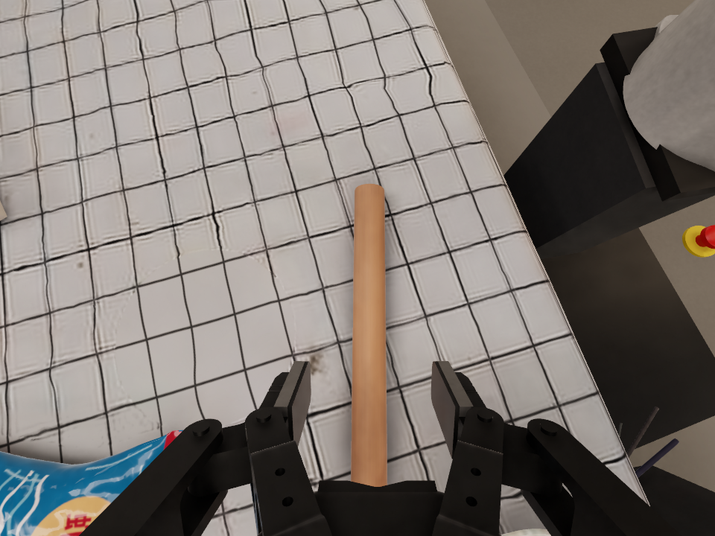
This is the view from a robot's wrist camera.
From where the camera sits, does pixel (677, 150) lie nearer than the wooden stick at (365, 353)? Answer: nope
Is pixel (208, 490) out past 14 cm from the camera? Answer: nope
